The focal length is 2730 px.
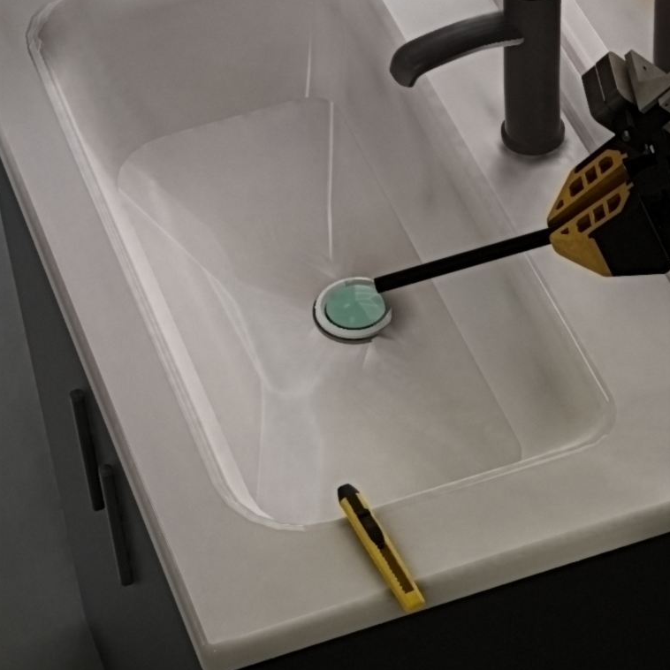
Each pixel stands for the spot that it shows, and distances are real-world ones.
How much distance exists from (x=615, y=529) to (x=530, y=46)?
360 mm

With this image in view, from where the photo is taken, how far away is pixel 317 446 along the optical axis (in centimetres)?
190.3

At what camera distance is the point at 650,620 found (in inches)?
70.93

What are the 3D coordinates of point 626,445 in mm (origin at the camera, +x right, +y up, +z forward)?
(185, -70, 1731)

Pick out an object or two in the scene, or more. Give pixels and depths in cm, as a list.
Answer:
- black pen [407,273]: 164.6 cm

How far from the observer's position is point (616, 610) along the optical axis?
5.844 ft

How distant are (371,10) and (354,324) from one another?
0.812 ft

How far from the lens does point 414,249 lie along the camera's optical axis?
201.1 centimetres

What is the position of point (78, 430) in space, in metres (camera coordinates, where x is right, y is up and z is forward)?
(-0.193, -0.071, 2.046)

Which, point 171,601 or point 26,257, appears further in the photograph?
point 26,257

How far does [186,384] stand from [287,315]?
21.1cm

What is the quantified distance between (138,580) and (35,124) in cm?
34.6

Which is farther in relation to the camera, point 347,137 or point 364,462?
point 347,137

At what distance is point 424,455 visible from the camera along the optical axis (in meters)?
1.882

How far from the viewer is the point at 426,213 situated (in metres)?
1.996

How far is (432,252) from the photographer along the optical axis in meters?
1.987

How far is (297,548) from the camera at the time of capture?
1689mm
